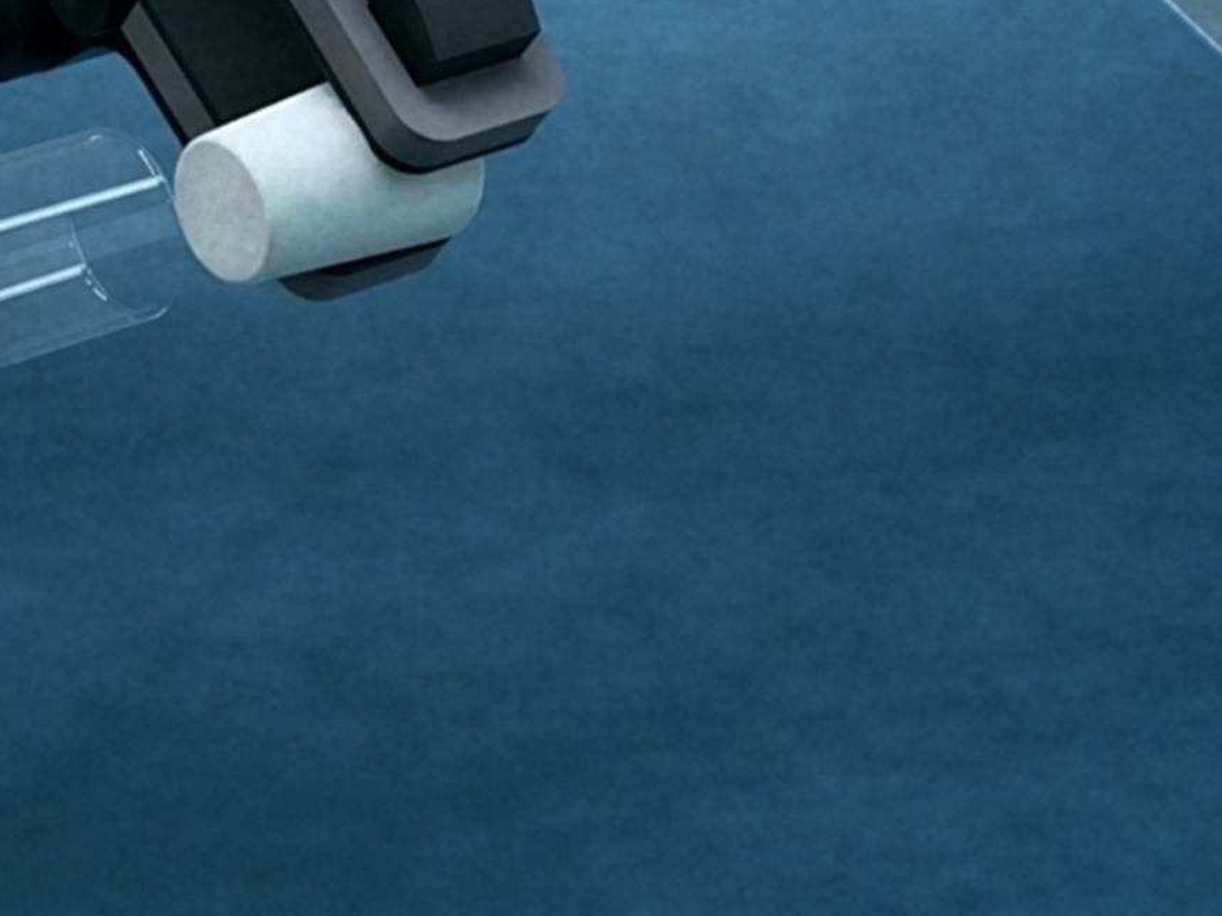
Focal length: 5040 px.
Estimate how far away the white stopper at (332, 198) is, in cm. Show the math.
Physical size ≈ 1.8 cm
Endpoints: (307, 90), (347, 260)
Size in the image = √((347 − 307)² + (260 − 90)²) = 175 px
Distance = focal length × physical size / size in the image = 5040 × 1.8 / 175 = 51.8 cm
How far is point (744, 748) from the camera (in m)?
0.708
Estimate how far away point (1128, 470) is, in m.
0.799
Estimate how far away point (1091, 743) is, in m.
0.708
